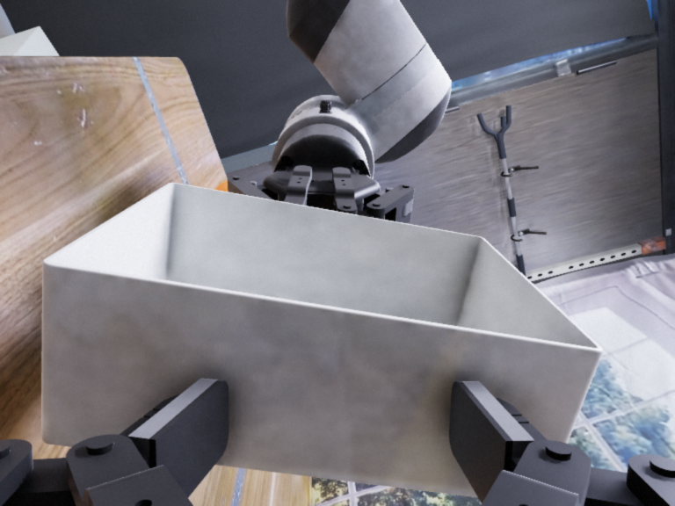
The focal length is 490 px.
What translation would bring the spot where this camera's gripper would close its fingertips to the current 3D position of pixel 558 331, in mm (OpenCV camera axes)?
(75, -19, 20)

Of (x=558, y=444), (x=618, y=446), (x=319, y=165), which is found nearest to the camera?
(x=558, y=444)

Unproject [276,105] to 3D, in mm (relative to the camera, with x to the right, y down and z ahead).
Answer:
(-247, -594, 1974)

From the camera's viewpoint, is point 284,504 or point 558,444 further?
point 284,504

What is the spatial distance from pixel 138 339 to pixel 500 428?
98mm

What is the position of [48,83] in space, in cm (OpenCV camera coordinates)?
(-23.2, -13.7, 39.4)

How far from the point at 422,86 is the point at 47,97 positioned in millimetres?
312

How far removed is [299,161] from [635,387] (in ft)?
2.54

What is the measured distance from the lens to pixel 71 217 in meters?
0.38

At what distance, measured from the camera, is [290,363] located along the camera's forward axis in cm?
14.1

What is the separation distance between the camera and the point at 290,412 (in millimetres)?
147

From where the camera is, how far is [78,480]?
0.286 feet

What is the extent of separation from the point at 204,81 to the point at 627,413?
177.5 cm

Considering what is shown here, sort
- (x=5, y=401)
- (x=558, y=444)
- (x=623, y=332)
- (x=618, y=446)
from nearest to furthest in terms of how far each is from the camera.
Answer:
(x=558, y=444) → (x=5, y=401) → (x=618, y=446) → (x=623, y=332)

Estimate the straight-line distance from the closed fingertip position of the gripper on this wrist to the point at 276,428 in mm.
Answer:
20

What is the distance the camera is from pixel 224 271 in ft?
0.83

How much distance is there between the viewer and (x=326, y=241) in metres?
0.25

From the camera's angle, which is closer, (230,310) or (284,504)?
(230,310)

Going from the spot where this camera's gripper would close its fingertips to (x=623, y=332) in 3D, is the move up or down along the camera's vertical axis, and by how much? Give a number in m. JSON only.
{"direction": "down", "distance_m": 0.107}

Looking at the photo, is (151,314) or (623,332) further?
(623,332)

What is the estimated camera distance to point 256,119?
1.99m

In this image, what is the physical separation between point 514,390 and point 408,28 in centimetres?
37.6

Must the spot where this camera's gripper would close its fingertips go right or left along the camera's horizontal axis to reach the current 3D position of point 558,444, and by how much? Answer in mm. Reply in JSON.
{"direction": "right", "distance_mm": 45}

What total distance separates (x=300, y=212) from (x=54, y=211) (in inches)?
8.59

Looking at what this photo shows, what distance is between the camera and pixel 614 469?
0.72m

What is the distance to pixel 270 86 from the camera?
6.341ft

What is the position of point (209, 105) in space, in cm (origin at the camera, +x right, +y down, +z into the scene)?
(-51.3, -59.1, 196.3)
